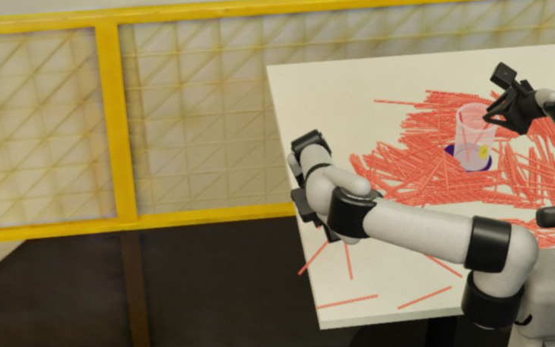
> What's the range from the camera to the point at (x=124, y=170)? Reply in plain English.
334 centimeters or so.
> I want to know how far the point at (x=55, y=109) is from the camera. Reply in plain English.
The depth is 320 centimeters.
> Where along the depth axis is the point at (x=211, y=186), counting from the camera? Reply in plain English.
347 centimeters or so.
